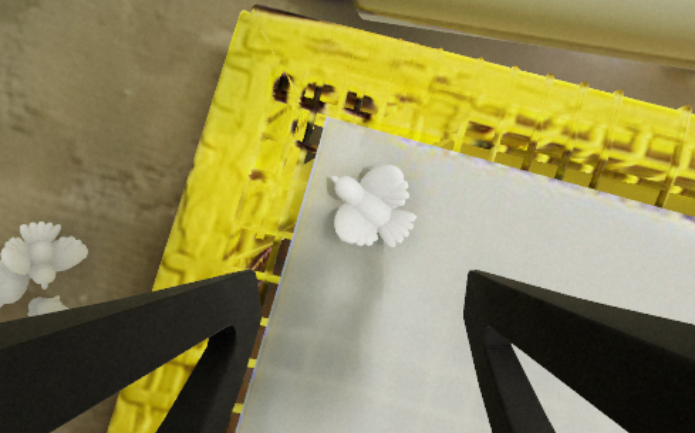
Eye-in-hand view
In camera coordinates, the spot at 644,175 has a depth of 4.5 inches.
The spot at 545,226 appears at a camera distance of 4.3 inches.
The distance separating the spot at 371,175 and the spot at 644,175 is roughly 4.3 inches.
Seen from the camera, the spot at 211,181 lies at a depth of 4.8 inches.
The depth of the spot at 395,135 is 4.6 inches.
